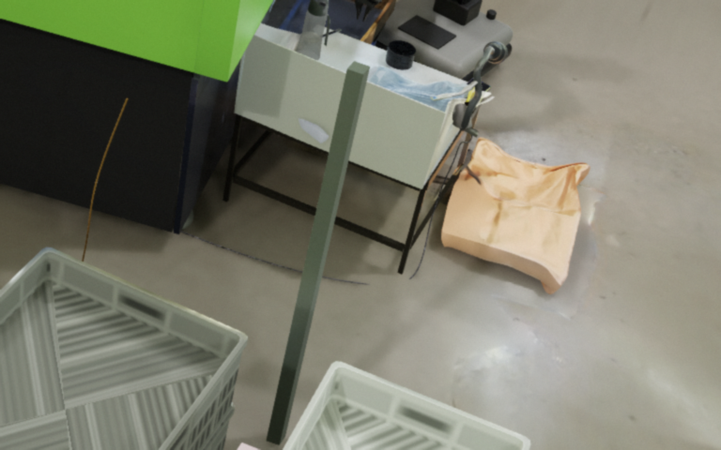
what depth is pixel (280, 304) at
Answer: About 14.2 feet
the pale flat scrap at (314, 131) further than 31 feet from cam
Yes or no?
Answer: No
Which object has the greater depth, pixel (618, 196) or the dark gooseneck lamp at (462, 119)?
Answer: Pixel (618, 196)
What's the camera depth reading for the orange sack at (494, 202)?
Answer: About 15.7 feet
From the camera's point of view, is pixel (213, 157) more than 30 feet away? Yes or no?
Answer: No
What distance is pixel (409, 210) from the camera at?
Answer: About 15.8 feet
